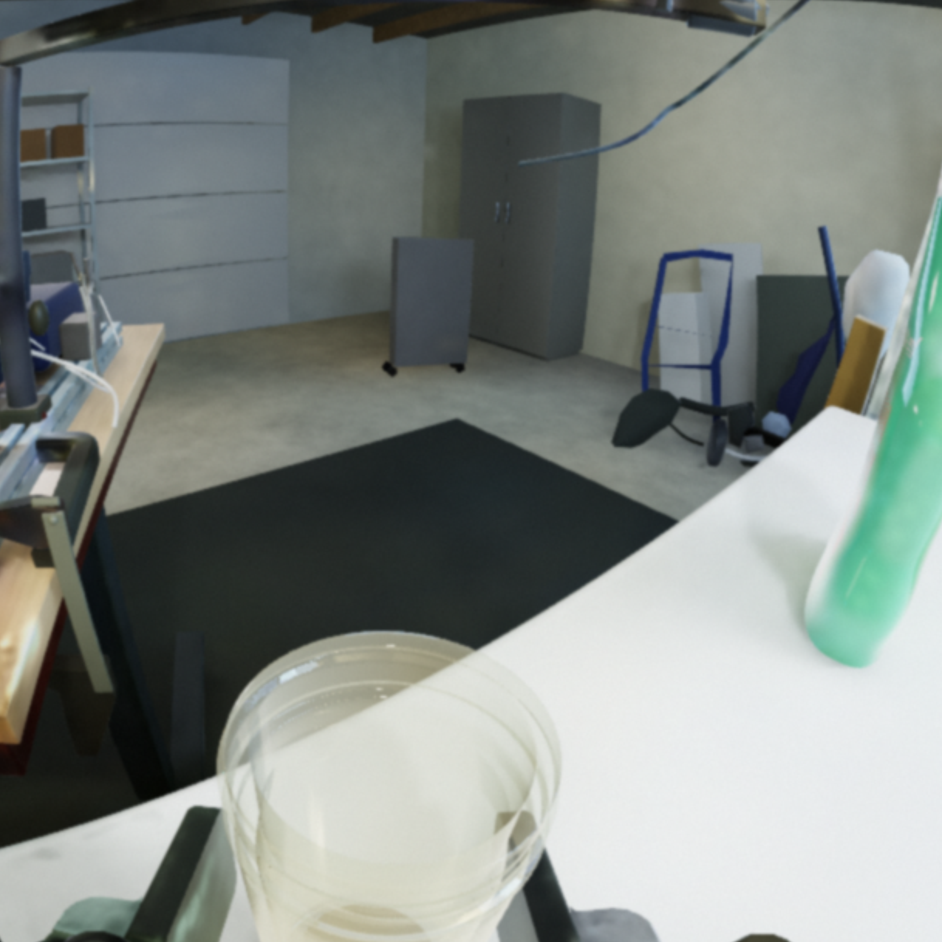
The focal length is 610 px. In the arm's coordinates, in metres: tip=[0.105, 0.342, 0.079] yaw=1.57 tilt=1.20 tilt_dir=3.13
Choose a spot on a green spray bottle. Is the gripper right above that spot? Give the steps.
Green spray bottle: pixel (935, 426)
Going straight down, the gripper lands at: (360, 921)
Gap right in the picture ≈ 0.204 m
Gap up in the picture ≈ 0.084 m
Picture right, in the arm's axes = (cos(yaw), sin(yaw)) = (cos(1.57), sin(1.57)) = (0.001, 1.000)
Picture up, in the arm's axes = (-sin(yaw), cos(yaw)) = (-1.000, 0.001)
Move = gap right · picture right + gap up · picture up = 0.204 · (0.001, 1.000) + 0.084 · (-1.000, 0.001) = (-0.084, 0.204) m
Goal = tip + move = (0.105, 0.342) + (-0.084, 0.204) = (0.021, 0.546) m
Distance to move = √((-0.084)² + 0.204²) = 0.221 m
Lined up (within 0.02 m)? 0.221 ≥ 0.02, so no
